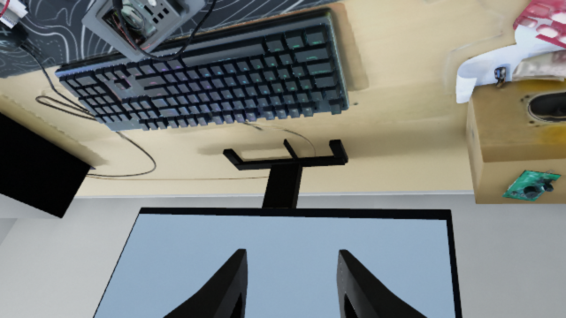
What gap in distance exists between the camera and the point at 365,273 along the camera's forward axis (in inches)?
3.50

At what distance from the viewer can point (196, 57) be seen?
0.392m

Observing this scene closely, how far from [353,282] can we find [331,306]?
33.7 cm

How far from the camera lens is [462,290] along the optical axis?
975mm

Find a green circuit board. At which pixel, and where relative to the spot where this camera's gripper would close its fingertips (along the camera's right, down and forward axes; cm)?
[530, 186], offset (26.8, -0.7, 22.8)

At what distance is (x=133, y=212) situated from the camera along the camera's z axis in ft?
5.758

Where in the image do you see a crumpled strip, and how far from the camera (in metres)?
[544, 66], 0.327 metres

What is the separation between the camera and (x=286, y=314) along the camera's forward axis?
0.403 m

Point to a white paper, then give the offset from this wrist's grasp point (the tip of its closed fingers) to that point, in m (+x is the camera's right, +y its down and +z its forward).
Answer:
[485,69], offset (0.232, -0.142, 0.249)

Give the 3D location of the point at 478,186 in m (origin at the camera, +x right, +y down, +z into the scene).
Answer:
(0.235, 0.033, 0.374)

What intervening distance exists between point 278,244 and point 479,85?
1.114 feet

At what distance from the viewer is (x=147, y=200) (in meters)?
1.768

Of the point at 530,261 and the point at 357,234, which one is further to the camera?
the point at 530,261

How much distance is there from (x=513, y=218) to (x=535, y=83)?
2.843 ft

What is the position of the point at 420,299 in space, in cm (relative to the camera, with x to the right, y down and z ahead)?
(15.7, 16.1, 35.5)

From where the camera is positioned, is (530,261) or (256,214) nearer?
(256,214)

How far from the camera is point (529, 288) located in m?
0.915

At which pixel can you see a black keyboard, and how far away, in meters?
[161,92], 0.457 meters

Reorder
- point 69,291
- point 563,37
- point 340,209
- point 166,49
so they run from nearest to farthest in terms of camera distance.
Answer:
point 563,37 < point 166,49 < point 340,209 < point 69,291

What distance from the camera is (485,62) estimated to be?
0.354 meters
